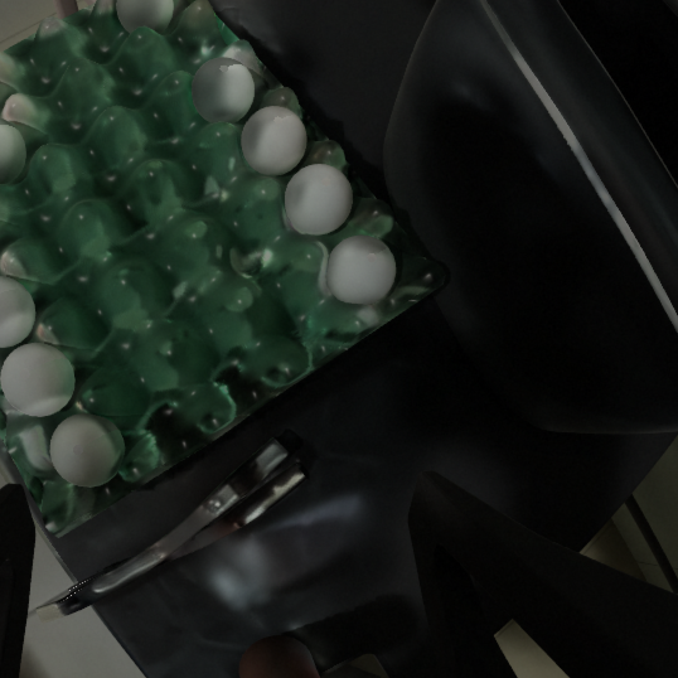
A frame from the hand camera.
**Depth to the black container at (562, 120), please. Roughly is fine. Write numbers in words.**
Twenty-five centimetres

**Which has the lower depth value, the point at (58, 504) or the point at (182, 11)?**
The point at (58, 504)

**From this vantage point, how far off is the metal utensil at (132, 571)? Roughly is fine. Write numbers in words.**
Thirty-five centimetres

